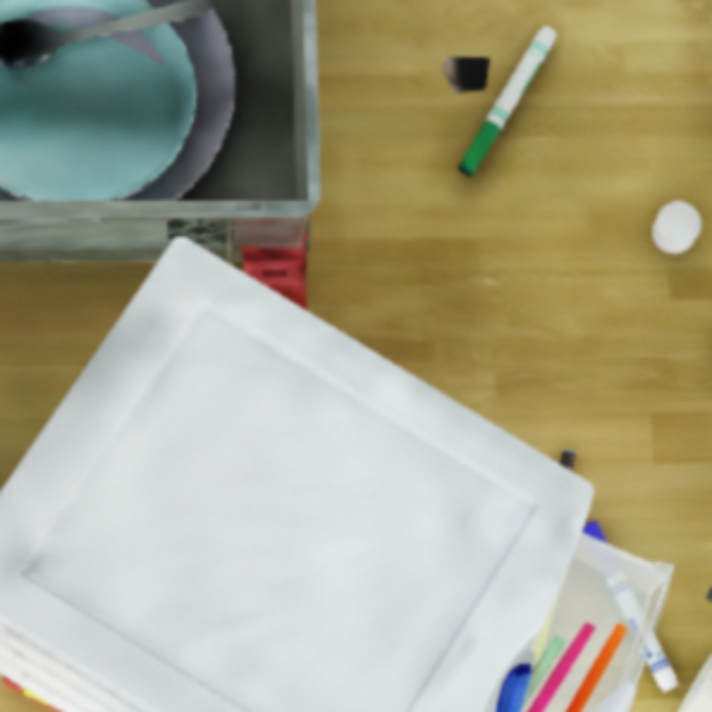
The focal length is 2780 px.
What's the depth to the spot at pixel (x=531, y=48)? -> The camera is separated from the spot at pixel (x=531, y=48) by 7.1 feet.
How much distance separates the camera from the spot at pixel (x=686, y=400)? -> Measured from the camera, the spot at pixel (x=686, y=400) is 6.9 feet away.
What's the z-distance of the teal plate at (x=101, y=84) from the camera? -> The distance from the camera to the teal plate at (x=101, y=84) is 7.0 feet.
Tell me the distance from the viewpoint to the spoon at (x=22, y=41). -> Looking through the camera, the spoon at (x=22, y=41) is about 7.0 feet away.
